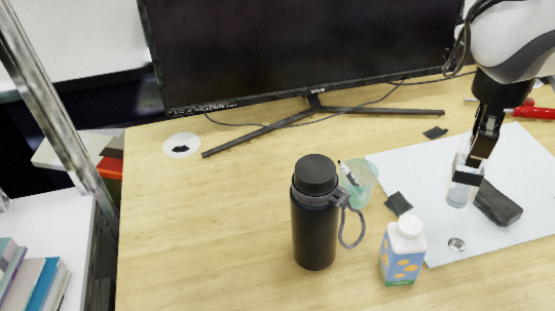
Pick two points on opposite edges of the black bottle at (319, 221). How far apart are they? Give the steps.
Physical size ~ 12.0 cm
Endpoints: (290, 221), (364, 221)
Size in the image = 364 - 290 = 74 px
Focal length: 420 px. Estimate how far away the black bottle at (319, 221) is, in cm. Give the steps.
Distance from the camera = focal length * physical size / size in the image = 420 * 12.0 / 74 = 68.1 cm
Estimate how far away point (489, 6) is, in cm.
41.0
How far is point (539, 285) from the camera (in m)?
0.728
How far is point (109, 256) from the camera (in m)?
1.693
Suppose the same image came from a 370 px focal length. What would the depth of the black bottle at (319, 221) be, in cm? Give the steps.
Distance from the camera = focal length * physical size / size in the image = 370 * 12.0 / 74 = 60.0 cm
